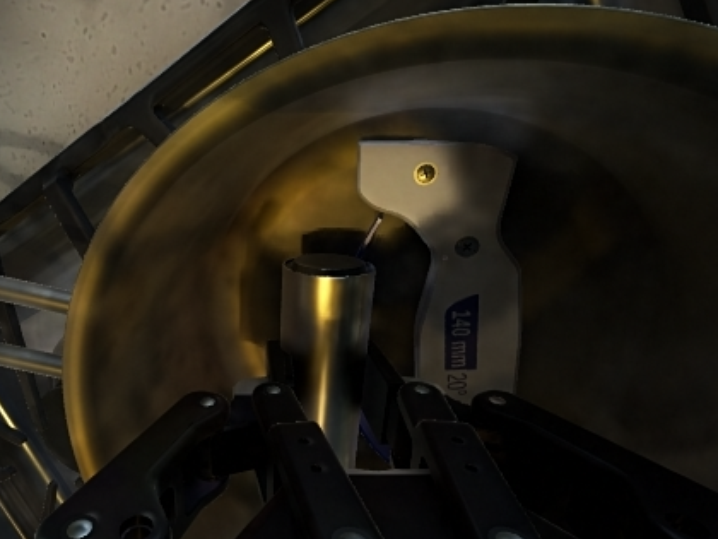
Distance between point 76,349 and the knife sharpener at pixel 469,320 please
About 13.2 centimetres apart.
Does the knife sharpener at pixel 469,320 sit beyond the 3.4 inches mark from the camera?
yes
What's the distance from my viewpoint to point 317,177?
It's roughly 17.8 centimetres from the lens.
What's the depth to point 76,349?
It's 9.3 centimetres away.
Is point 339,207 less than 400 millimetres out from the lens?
yes
